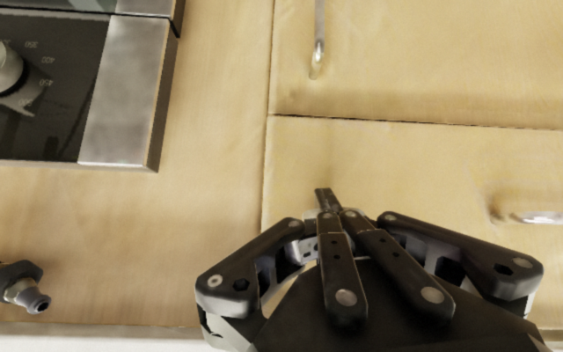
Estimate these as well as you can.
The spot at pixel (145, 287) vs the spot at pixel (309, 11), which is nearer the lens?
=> spot at pixel (145, 287)
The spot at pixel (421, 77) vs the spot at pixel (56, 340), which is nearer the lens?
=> spot at pixel (56, 340)
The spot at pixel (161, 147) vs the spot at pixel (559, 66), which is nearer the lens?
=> spot at pixel (161, 147)
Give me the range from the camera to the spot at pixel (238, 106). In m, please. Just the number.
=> 0.212
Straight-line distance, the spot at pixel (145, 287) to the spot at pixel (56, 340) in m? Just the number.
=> 0.051
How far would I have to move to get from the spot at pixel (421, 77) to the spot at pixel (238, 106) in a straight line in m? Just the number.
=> 0.166
